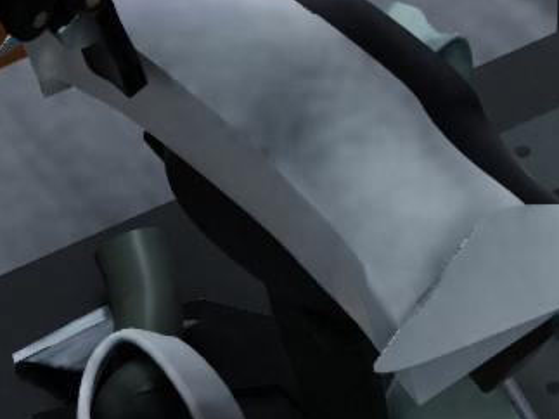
[request] So how far away from us is the white curved shell at (244, 44) in this picture?
A) 5.23 meters
B) 1.17 meters
C) 0.55 meters
D) 2.48 meters
[reply] B
[request] Looking at this photo, what's the depth of the spot at (23, 373)?
A) 1.39 meters
B) 0.90 meters
[reply] A
[request] In this image, is the spot at (33, 274) over 0.7 meters away from the camera?
A) No
B) Yes
[reply] B
[request] Depth of the spot at (83, 26) from the viewer?
A) 0.55 meters
B) 0.13 meters
C) 1.13 meters
D) 0.26 meters
[reply] C
[request] I need to know if the spot at (61, 61) is closer than 0.74 meters to the camera.
A) No
B) Yes
[reply] A
[request] Work out how much farther the spot at (473, 388) lies from the camera than the spot at (436, 248) does.
A) 1.43 meters
B) 0.37 meters
C) 0.73 meters
D) 0.19 meters
[reply] D
[request] What's the spatial distance between the spot at (23, 373) and the white curved shell at (244, 44)?
A) 0.14 meters
B) 0.08 meters
C) 0.25 meters
[reply] C
